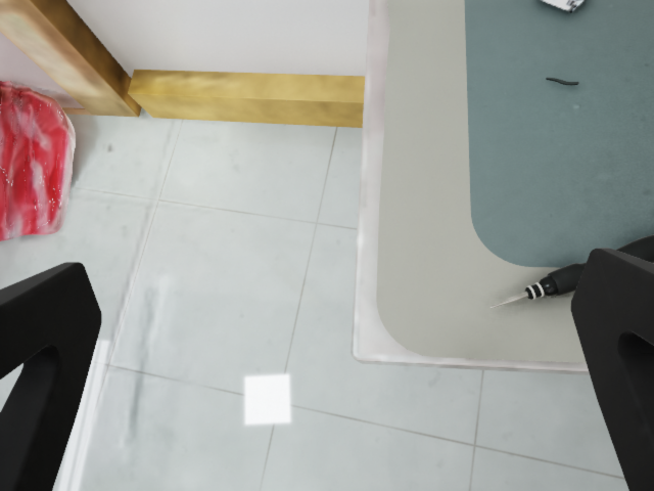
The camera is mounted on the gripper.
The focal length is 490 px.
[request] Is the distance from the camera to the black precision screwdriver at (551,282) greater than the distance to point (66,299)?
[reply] yes
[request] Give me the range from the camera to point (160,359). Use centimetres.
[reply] 93.1 centimetres
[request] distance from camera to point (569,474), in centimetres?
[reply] 78.5 centimetres
